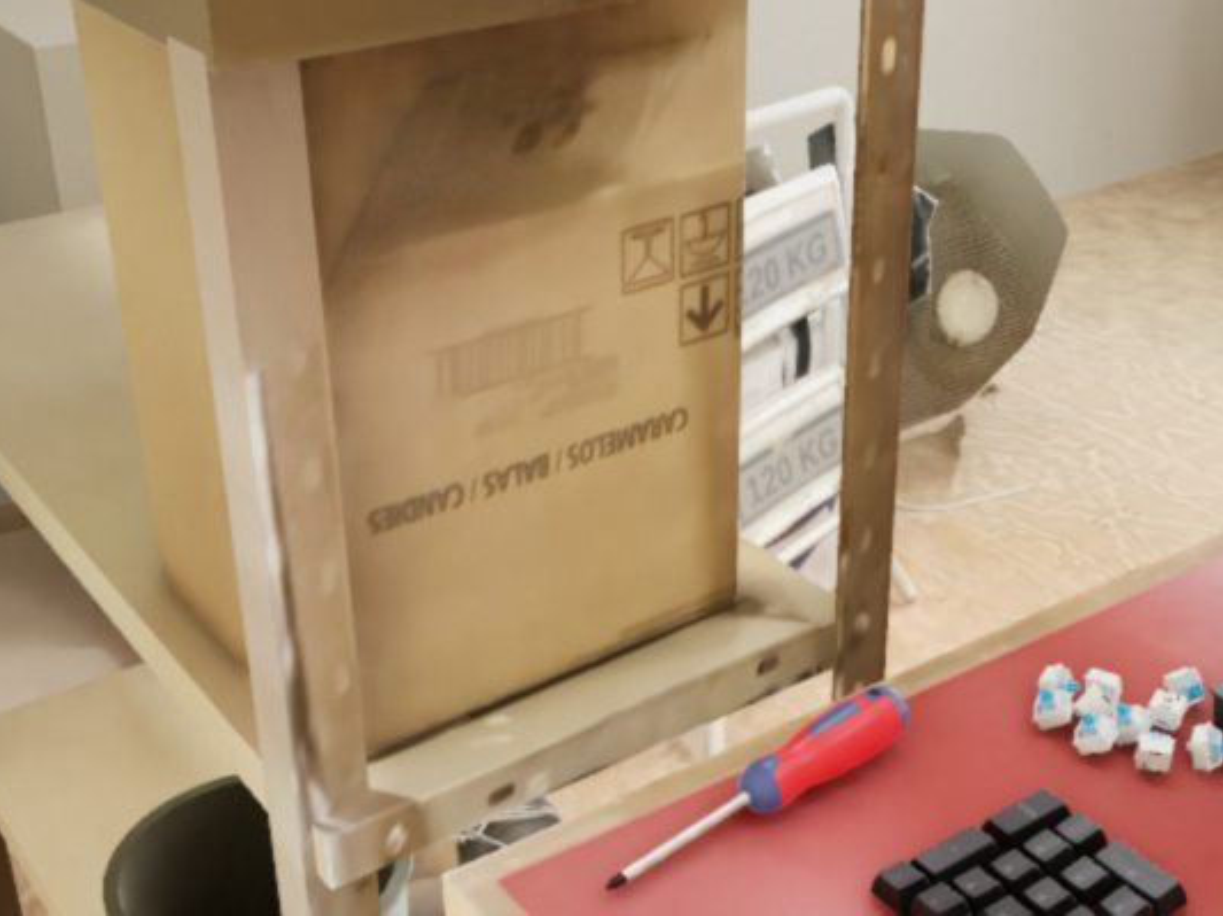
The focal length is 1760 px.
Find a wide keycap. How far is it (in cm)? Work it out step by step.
Position in the image: (1139, 878)
Edge pixels: (1099, 852), (1180, 906)
Size in pixels = sqrt((1180 - 1099)**2 + (906 - 852)**2) = 97 px
Physical size ~ 3.6 cm
Distance from the camera = focal length * physical size / size in pixels = 1760 * 3.6 / 97 = 65.3 cm
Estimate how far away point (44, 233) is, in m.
1.52
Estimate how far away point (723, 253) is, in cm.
88.6
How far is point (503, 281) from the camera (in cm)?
80.8
